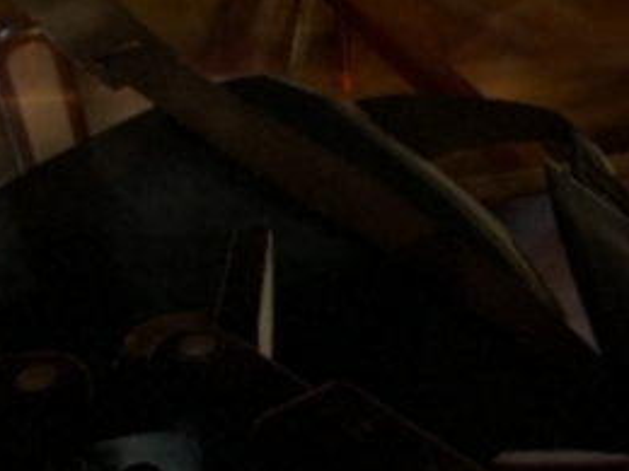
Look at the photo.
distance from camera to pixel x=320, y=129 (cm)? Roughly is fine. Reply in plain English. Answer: The distance between the camera and pixel x=320, y=129 comes out to 22 centimeters.
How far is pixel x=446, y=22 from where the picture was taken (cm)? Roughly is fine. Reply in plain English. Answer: In this image, the depth of pixel x=446, y=22 is roughly 68 centimeters.
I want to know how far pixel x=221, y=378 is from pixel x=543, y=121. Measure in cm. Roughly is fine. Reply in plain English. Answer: The estimated distance from pixel x=543, y=121 to pixel x=221, y=378 is 23 centimeters.
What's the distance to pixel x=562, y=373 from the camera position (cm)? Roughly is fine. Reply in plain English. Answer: Relative to the camera, pixel x=562, y=373 sits at a depth of 24 centimeters.
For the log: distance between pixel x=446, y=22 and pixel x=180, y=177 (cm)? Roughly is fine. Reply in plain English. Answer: Measured in 3D, the distance from pixel x=446, y=22 to pixel x=180, y=177 is 52 centimeters.
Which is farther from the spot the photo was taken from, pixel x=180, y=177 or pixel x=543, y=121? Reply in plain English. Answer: Between pixel x=543, y=121 and pixel x=180, y=177, the one that lies farther from the camera is pixel x=543, y=121.
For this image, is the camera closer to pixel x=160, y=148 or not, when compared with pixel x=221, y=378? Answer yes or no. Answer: no
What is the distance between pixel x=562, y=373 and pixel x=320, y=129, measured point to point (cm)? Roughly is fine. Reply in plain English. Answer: Between pixel x=562, y=373 and pixel x=320, y=129, the distance is 9 centimeters.
